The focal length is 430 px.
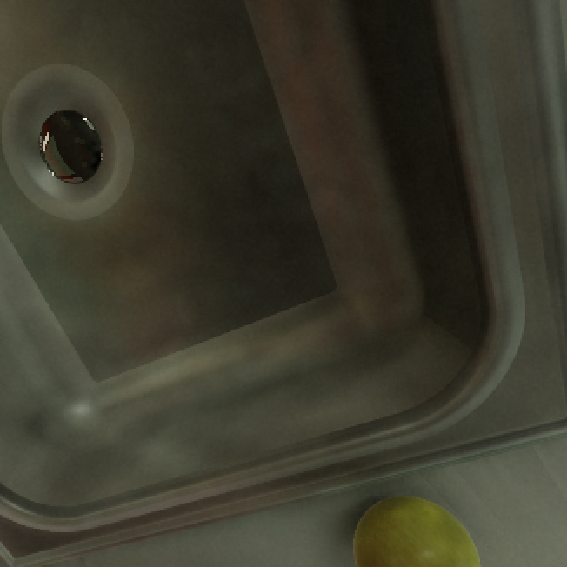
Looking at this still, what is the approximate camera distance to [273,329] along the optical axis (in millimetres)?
324

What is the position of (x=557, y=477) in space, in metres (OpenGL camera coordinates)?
(0.136, -0.108, -0.245)

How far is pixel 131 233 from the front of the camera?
303mm

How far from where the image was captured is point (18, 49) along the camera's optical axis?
27.3cm

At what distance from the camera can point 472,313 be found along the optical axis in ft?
0.773

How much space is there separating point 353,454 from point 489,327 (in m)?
0.088

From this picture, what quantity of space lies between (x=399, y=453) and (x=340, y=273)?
132 millimetres

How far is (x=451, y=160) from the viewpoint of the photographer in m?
0.211

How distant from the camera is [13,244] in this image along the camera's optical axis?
29.4 centimetres

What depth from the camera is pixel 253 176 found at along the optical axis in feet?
0.990

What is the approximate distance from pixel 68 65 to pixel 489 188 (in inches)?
9.73

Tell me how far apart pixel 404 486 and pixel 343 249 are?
0.155m

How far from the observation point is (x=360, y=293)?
0.322 m

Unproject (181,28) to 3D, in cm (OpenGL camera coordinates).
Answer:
(-6.8, 13.9, -28.0)

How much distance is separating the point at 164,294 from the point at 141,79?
0.135 m

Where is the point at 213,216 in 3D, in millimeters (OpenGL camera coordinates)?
(-55, 38, -305)

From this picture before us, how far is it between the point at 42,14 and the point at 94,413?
10.66 inches

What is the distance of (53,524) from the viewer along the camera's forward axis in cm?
22.6
